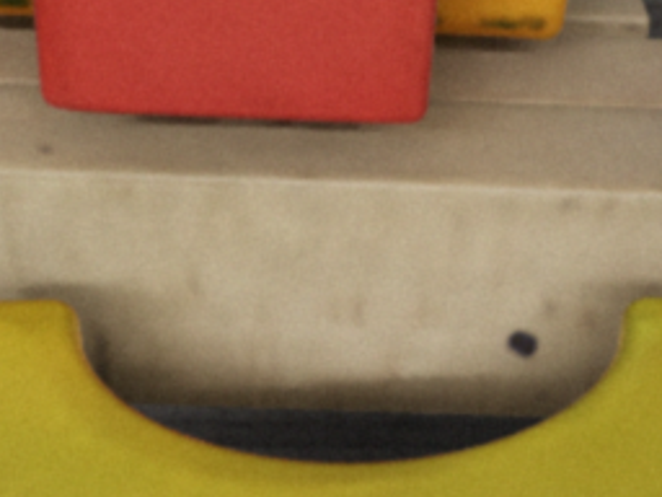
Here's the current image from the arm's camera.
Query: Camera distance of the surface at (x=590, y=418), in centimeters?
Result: 9.2 cm
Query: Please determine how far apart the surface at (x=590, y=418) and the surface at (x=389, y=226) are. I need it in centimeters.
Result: 3.0 cm
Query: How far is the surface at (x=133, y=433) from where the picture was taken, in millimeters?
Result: 92 mm
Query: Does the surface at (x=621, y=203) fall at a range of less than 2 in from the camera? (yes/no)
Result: no
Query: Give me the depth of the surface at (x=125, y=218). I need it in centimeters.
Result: 11.7 cm
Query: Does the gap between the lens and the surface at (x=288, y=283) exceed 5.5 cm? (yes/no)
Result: yes
